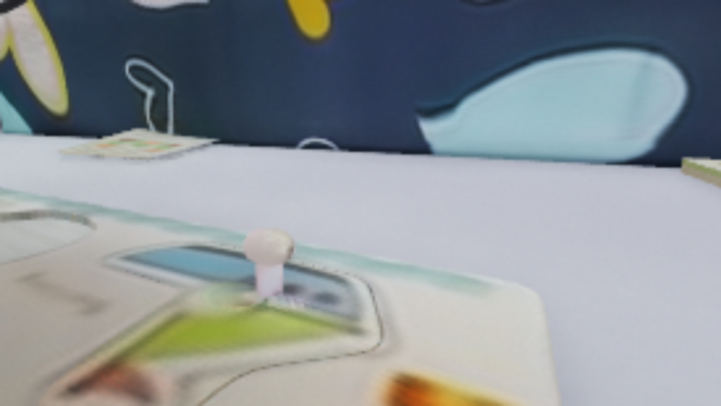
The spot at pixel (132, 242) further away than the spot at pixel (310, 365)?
Yes
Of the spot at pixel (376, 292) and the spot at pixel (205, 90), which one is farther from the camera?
The spot at pixel (205, 90)
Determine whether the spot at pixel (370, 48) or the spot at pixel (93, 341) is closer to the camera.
The spot at pixel (93, 341)
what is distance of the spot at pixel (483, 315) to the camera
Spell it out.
Eight centimetres
